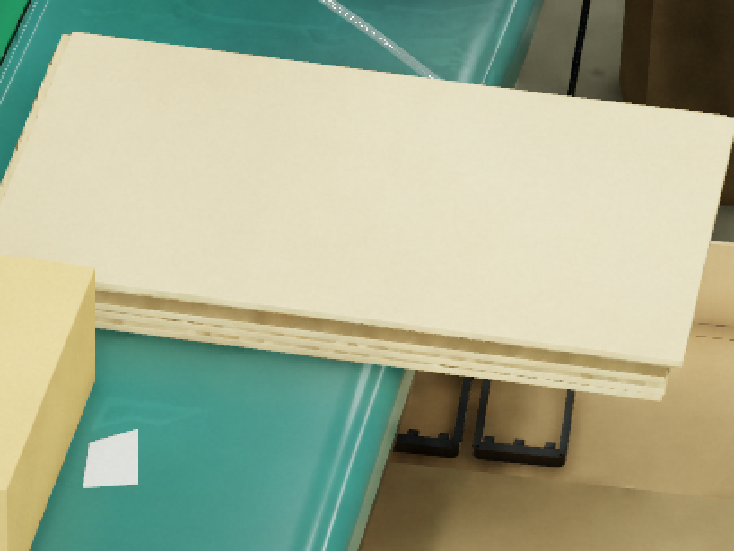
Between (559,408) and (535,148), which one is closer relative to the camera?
(535,148)

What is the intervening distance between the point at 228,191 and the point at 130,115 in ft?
0.37

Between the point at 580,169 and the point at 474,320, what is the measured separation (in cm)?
19.4

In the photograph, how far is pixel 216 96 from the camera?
368.7 centimetres

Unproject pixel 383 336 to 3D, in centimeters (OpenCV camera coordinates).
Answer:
(1.1, 4.1, 349.7)

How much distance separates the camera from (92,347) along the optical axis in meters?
3.45

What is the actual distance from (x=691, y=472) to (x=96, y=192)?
543 mm

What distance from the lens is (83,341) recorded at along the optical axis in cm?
341.7

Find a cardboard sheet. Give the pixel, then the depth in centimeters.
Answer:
[598, 259], 354.3 centimeters

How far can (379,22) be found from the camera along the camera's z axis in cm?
383.7

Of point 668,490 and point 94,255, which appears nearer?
point 94,255

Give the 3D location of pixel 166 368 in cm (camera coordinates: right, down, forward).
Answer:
(-13.5, 6.3, 349.3)

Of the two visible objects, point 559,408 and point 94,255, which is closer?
point 94,255

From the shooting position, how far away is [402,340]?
349.4 centimetres

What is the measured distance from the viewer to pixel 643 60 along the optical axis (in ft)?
15.99

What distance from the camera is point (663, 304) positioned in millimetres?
3505

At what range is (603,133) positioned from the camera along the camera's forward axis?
3664 millimetres

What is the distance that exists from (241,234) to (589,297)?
24.5 cm
